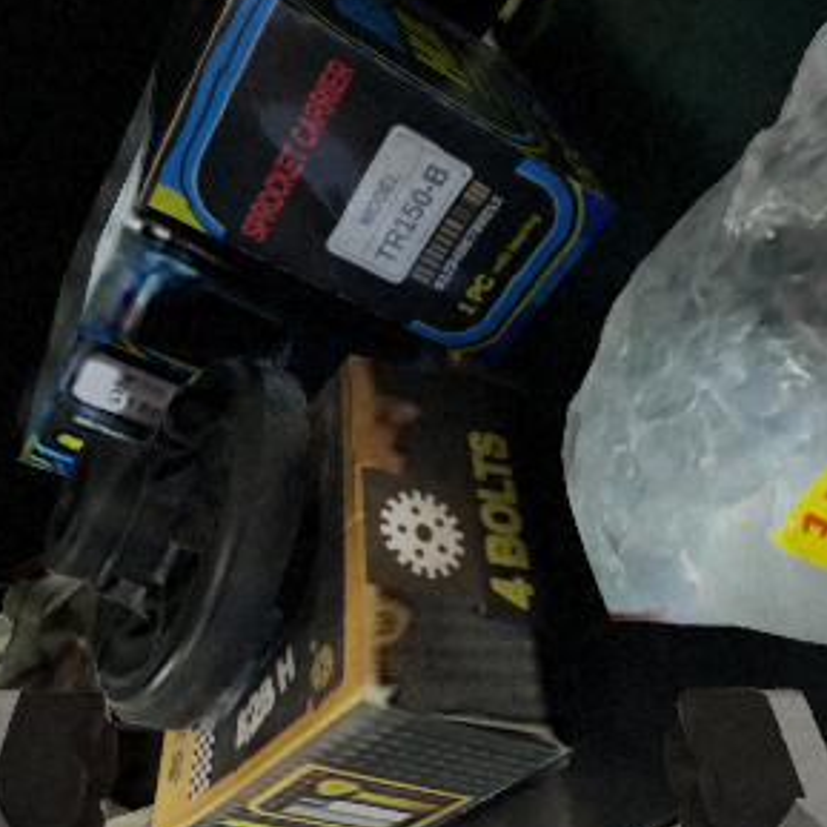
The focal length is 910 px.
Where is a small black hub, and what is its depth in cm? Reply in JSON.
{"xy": [181, 516], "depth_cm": 26.5}
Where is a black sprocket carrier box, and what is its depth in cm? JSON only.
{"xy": [416, 118], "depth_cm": 28.5}
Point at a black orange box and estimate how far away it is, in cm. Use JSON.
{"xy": [367, 625], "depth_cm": 23.8}
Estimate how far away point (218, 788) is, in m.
0.277
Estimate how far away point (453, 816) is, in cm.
28.8
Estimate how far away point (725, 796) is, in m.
0.108
